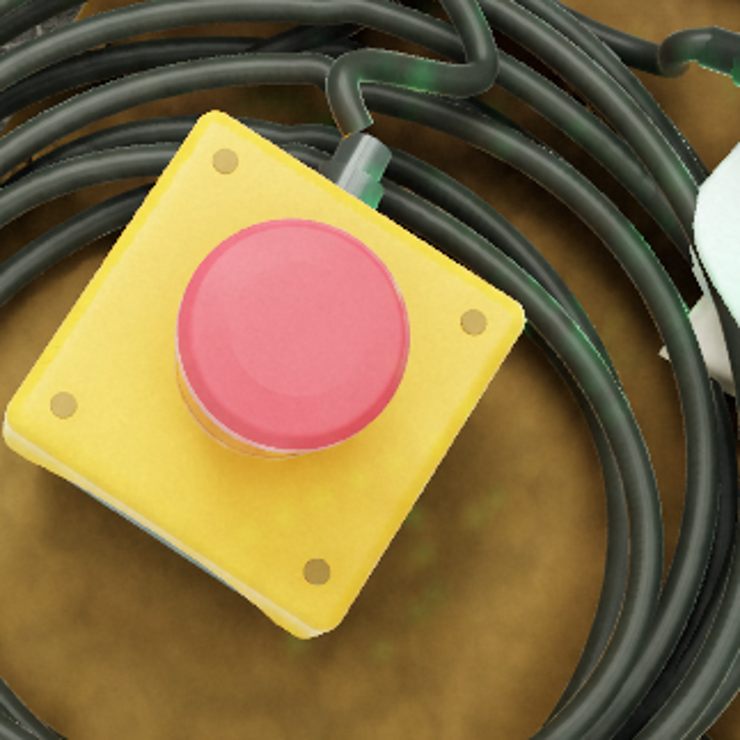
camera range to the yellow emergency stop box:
46.2 centimetres.
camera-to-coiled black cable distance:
52.5 centimetres.
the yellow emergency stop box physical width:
7.4 centimetres.
